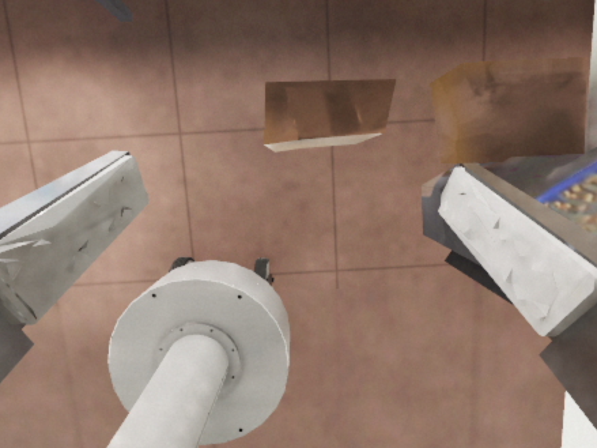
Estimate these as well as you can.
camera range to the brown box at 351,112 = 67.3 centimetres.
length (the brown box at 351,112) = 32.6 centimetres.
